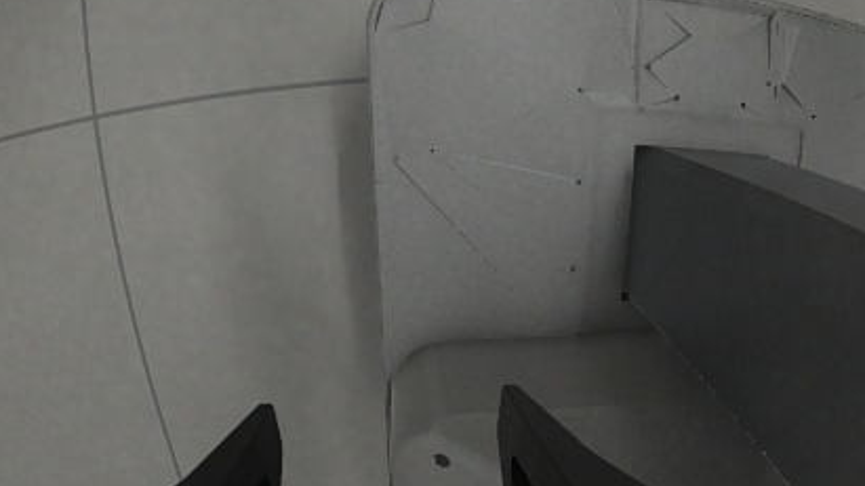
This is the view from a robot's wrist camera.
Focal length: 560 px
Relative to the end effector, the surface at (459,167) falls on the right.
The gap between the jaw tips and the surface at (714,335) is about 0.23 m.
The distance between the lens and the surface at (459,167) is 0.37 m.
